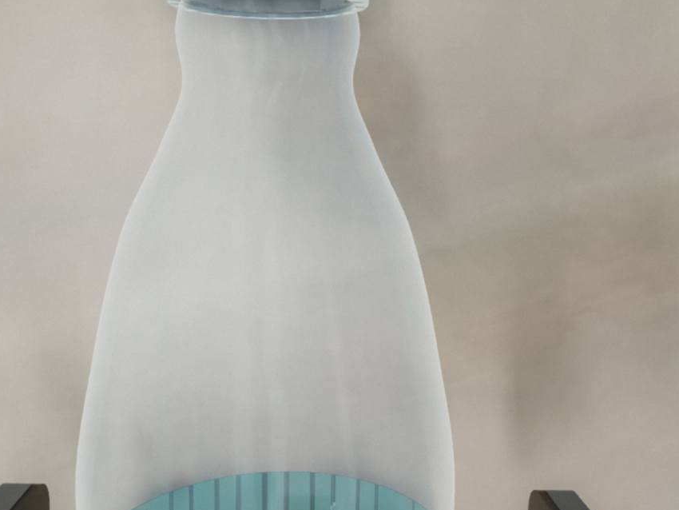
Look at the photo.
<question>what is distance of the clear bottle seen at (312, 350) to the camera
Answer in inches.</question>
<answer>4.3 in, roughly.</answer>
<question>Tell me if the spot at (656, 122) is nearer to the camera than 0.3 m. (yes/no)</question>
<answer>Yes</answer>
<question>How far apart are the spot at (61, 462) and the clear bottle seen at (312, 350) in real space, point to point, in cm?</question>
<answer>Estimated: 8.9 cm.</answer>
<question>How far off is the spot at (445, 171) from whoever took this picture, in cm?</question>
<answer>The camera is 16.4 cm from the spot at (445, 171).</answer>
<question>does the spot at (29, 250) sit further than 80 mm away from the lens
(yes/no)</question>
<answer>Yes</answer>
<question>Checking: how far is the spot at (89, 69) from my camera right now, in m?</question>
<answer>The camera is 0.159 m from the spot at (89, 69).</answer>
